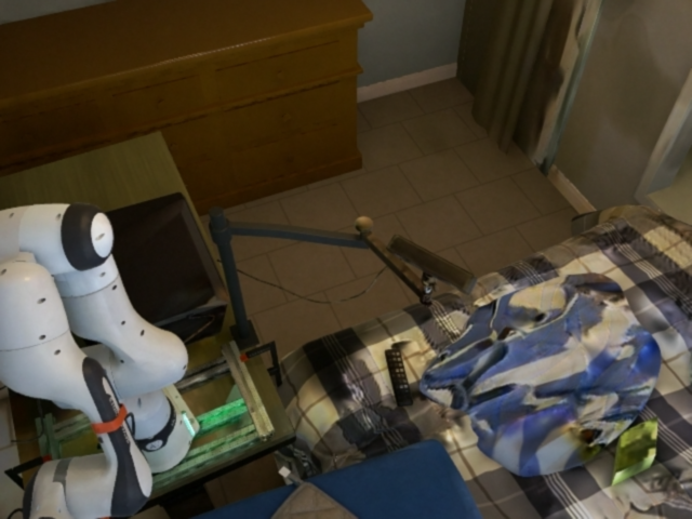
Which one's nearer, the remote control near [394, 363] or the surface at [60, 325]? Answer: The surface at [60, 325]
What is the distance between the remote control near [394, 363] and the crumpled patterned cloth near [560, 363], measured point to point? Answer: About 0.43 meters
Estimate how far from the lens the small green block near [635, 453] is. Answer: About 1.49 meters
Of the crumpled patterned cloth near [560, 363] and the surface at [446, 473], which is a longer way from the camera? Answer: The crumpled patterned cloth near [560, 363]
